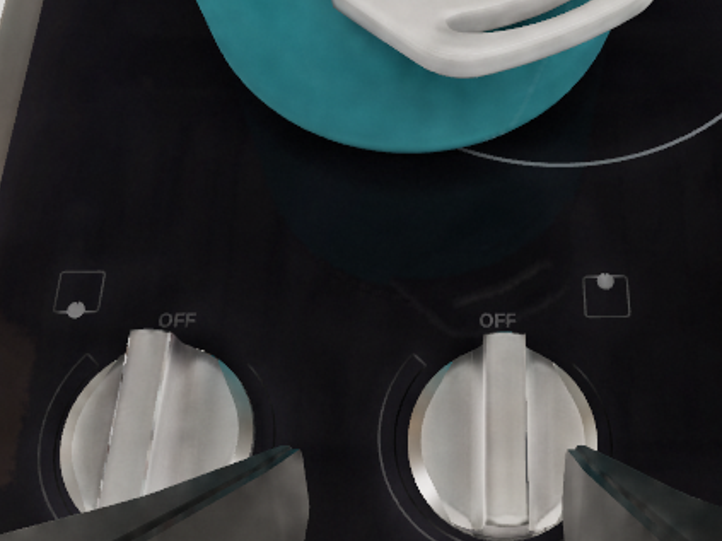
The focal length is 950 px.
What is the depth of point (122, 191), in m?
0.24
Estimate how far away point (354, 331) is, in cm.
22.1
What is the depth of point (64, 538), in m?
0.06
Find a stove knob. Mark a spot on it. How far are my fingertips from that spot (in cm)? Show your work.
Where the fingertips would meet: at (434, 475), depth ≈ 11.8 cm
Stove knob: at (502, 391), depth ≈ 19.5 cm
Forward = object depth - fingertip depth = 19.5 - 11.8 = 7.7 cm
Right of the fingertips ≈ 1.1 cm
Down from the fingertips ≈ 0.7 cm
Straight-line distance = √(forward² + right² + down²) = √(7.7² + 1.1² + 0.7²) = 7.8 cm
